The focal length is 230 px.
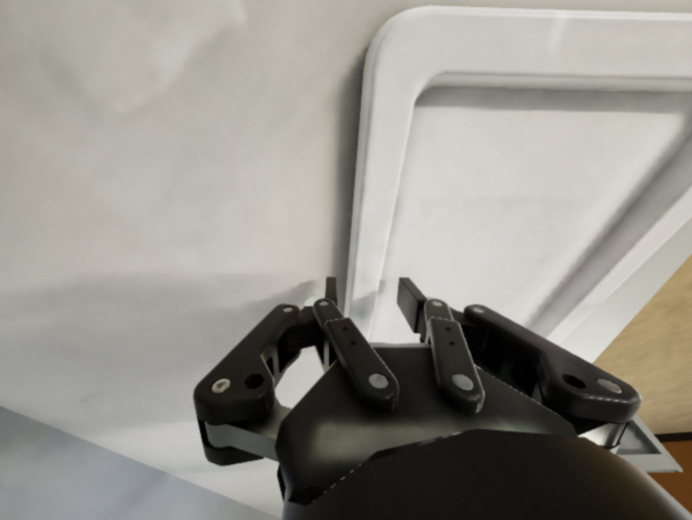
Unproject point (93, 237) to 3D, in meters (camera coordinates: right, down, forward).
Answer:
(-0.178, -0.016, 0.145)

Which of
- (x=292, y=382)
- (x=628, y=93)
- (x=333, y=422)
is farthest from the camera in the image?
(x=292, y=382)

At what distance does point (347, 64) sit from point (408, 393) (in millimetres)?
137

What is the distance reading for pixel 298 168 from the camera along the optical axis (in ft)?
0.42

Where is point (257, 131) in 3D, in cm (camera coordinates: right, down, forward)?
(-4.9, -6.9, 11.6)

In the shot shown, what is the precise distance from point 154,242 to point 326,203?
0.13 metres

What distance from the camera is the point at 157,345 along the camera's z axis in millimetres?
223

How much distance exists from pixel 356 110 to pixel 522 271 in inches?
6.72

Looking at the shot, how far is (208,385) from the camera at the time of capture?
0.07 m

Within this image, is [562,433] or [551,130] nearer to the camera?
[562,433]

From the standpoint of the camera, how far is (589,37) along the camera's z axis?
0.307ft

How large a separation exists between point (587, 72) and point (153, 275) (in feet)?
0.91

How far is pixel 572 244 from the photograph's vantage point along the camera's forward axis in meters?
0.17

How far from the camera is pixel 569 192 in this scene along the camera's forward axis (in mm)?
149

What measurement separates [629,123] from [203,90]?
21.6cm

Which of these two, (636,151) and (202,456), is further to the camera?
(202,456)

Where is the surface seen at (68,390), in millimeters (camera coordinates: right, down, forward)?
(-358, 165, 270)

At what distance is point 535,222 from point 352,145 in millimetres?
132

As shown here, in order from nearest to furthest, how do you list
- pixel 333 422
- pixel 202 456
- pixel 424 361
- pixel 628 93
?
pixel 333 422, pixel 424 361, pixel 628 93, pixel 202 456

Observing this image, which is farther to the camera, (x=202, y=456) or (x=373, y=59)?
(x=202, y=456)

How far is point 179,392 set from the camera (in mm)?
287

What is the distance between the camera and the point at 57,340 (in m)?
0.21

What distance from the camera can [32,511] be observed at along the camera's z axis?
30.7 cm
